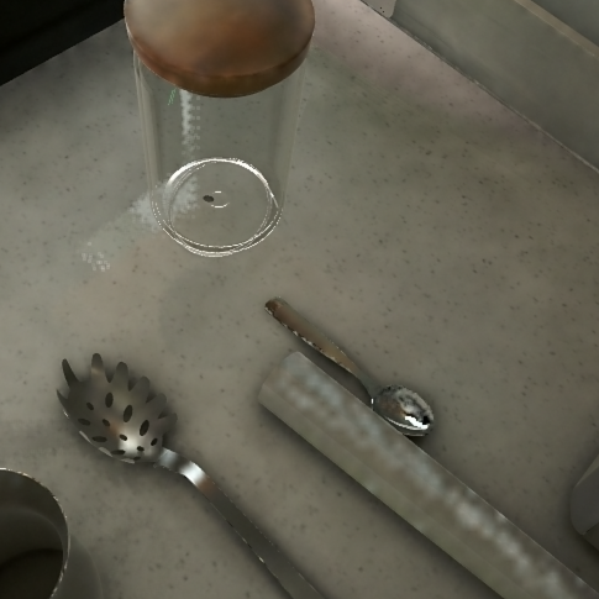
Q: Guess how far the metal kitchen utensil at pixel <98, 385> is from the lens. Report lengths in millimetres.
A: Roughly 612 mm from the viewpoint.
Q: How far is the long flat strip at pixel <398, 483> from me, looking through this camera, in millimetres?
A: Roughly 570 mm.
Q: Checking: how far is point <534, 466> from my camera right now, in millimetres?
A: Maybe 623 mm.
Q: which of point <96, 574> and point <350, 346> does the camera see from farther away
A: Point <350, 346> is further away.
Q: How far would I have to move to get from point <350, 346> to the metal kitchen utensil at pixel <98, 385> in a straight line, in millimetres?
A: Looks like 187 mm.
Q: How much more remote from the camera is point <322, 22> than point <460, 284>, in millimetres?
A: Point <322, 22> sits 135 mm further back.
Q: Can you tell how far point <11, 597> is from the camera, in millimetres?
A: About 549 mm.
